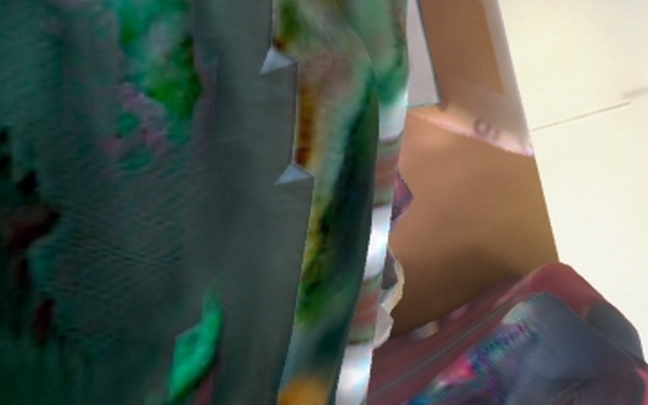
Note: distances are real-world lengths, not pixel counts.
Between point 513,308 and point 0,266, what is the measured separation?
1.143 feet

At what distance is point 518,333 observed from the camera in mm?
435

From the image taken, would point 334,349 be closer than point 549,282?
Yes

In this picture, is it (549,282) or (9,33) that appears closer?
(9,33)

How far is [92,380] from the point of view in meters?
0.133

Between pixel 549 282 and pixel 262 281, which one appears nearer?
pixel 262 281

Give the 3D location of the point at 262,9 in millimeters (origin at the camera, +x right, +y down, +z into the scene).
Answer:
(-7, -22, 114)

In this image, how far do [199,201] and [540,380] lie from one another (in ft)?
1.071

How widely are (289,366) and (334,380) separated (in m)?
0.013

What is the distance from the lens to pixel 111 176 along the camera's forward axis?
131 millimetres

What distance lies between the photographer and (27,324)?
132mm

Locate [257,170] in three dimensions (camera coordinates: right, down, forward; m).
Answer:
(-0.008, -0.004, 0.125)

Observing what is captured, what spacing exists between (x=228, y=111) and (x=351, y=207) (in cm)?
2.0

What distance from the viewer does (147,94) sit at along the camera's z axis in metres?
0.123

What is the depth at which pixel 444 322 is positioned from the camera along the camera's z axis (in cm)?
52.2

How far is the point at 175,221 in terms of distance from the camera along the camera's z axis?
0.433ft

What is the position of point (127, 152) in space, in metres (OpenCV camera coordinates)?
(-0.026, -0.006, 0.129)

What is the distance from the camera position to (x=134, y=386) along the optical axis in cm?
13.0

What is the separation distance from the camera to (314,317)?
127 mm
